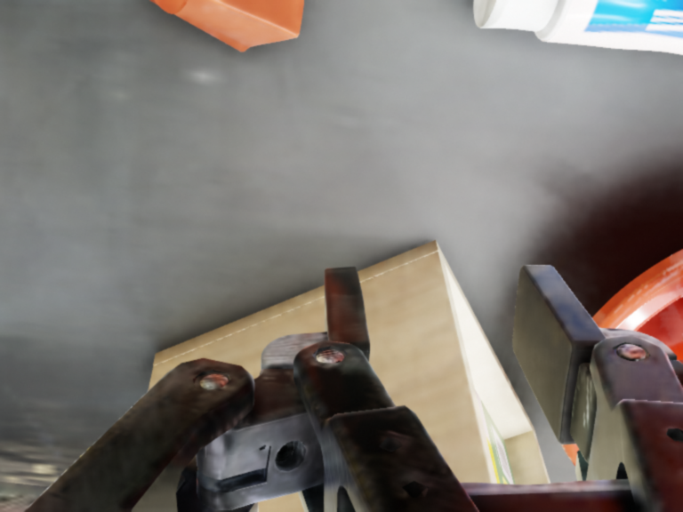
(1) lateral offset of the surface at 590,41 from the gripper fingers?
[A] left by 6.4 cm
[B] right by 6.4 cm
Solution: [B]
(2) Could you tell me the side and height adjustment to line the gripper up with the surface at 449,37?
[A] left by 2.5 cm / down by 4.2 cm
[B] right by 2.5 cm / down by 4.2 cm
[C] left by 2.5 cm / up by 4.2 cm
[D] right by 2.5 cm / up by 4.2 cm
Solution: [D]
(3) How far off is the surface at 89,201 from whoever took this picture?
[A] 21.2 cm
[B] 14.6 cm
[C] 31.0 cm
[D] 45.1 cm
Solution: [C]
(4) would 4.1 cm of forward travel leave the gripper short of the surface at 590,41
[A] Yes
[B] No
Solution: [A]
(5) Exercise: find the lateral displacement from the fingertips to the surface at 89,201.
[A] right by 11.4 cm
[B] left by 11.4 cm
Solution: [B]
(6) how far do I still have to push forward to be even with the surface at 449,37
[A] 7.0 cm
[B] 40.3 cm
[C] 12.5 cm
[D] 22.5 cm
Solution: [C]
